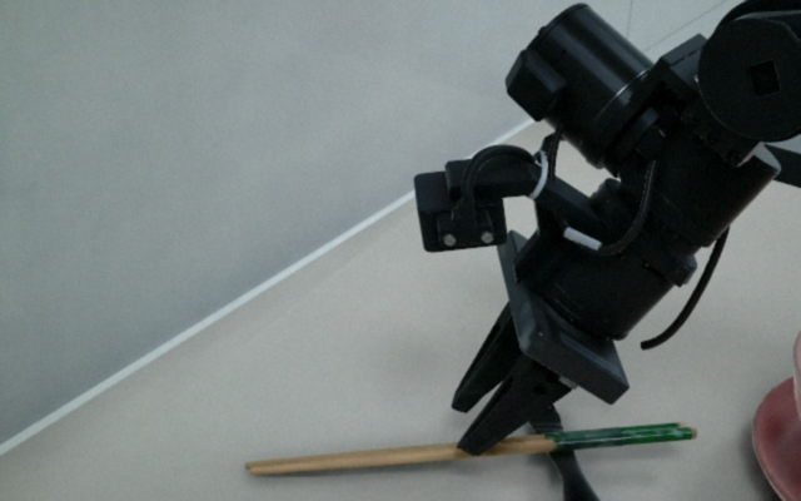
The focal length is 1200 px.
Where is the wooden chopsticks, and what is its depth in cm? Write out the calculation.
Location: (444, 450)
Edges: (245, 467), (696, 430)
Apparent size = sqrt((696 - 245)**2 + (467 - 430)**2) = 453 px
Actual size ~ 23.9 cm
Depth = focal length * actual size / apparent size = 1200 * 23.9 / 453 = 63.3 cm
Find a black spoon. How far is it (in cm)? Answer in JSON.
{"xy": [573, 486], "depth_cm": 59.5}
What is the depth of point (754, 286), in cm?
82.1
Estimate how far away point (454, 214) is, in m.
0.536
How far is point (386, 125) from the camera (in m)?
0.869
